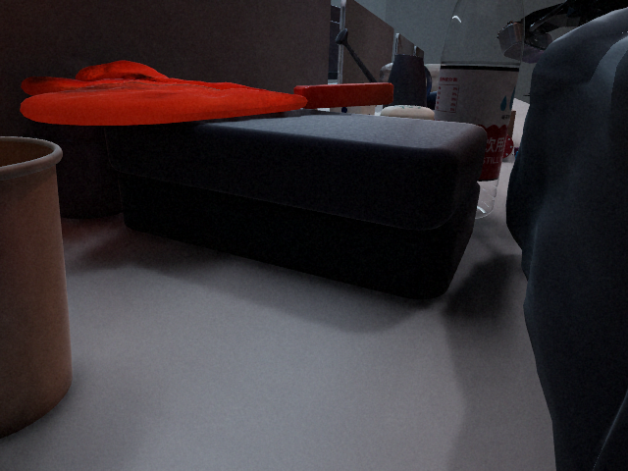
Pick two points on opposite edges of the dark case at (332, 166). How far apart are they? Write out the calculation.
Physical size ≈ 25.5 cm
Edges: (107, 146), (477, 179)
Apparent size = √((477 - 107)² + (179 - 146)²) = 371 px
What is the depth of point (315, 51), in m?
1.093
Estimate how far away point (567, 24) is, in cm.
33.2
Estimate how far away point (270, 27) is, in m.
0.812
